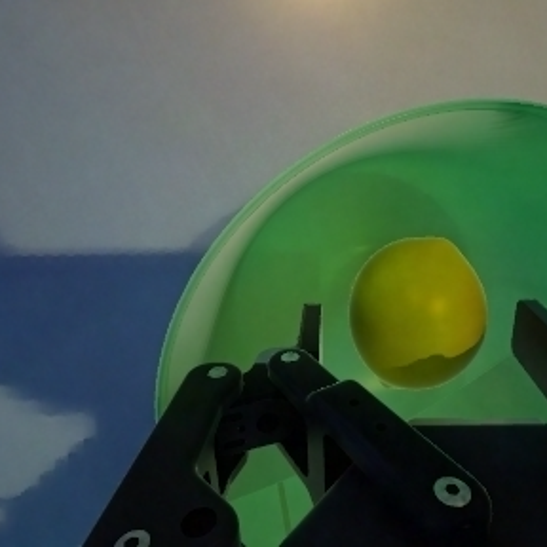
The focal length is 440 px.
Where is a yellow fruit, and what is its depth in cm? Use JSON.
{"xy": [428, 323], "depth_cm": 14.8}
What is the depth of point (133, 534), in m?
0.068
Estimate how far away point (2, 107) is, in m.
0.143
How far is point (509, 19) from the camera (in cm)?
17.1
